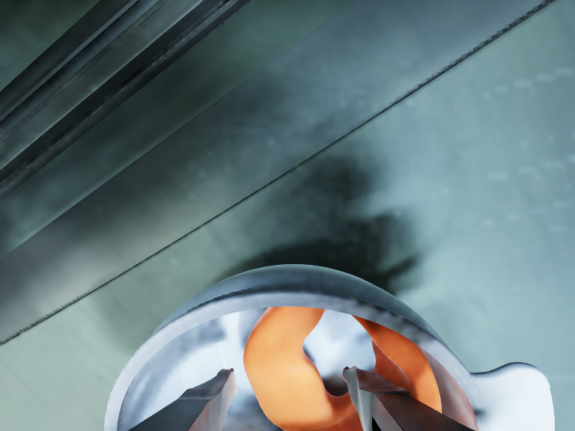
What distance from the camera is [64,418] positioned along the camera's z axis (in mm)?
162

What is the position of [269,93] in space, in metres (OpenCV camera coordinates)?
(-0.007, -0.050, 0.114)

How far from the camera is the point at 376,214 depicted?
0.12 metres

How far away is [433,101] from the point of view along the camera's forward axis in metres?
0.11

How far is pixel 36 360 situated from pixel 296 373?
0.463 ft

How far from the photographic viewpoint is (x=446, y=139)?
114mm

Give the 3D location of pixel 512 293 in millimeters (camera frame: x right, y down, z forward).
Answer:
(103, 36, 129)

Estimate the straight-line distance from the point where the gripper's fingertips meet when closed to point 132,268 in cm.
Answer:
8.7

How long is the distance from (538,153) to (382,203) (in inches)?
2.52

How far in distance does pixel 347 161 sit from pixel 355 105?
0.87 inches

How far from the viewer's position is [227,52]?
0.367ft

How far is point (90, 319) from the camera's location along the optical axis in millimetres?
143

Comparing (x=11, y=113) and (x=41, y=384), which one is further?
(x=41, y=384)

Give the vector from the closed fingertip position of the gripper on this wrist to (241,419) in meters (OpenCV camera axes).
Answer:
(-0.024, 0.035, 0.016)

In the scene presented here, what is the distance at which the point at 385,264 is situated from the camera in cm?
12.9

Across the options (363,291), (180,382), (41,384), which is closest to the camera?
(363,291)

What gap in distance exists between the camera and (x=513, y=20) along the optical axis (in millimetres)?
104

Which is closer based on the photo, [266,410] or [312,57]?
[312,57]

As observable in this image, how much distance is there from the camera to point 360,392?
4.03 inches

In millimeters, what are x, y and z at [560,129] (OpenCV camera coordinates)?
(108, -34, 111)

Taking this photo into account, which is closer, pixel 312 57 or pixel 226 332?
pixel 312 57

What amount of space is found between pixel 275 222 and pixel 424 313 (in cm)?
8.3

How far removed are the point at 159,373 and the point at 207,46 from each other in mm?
131

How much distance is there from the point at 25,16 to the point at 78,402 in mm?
191

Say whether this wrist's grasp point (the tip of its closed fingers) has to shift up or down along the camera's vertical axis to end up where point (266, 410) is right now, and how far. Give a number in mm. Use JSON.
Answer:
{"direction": "down", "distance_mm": 26}

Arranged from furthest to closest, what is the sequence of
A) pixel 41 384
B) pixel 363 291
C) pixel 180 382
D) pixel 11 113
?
1. pixel 41 384
2. pixel 180 382
3. pixel 11 113
4. pixel 363 291

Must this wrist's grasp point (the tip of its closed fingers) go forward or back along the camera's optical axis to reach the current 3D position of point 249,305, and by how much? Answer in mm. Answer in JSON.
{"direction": "back", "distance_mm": 52}
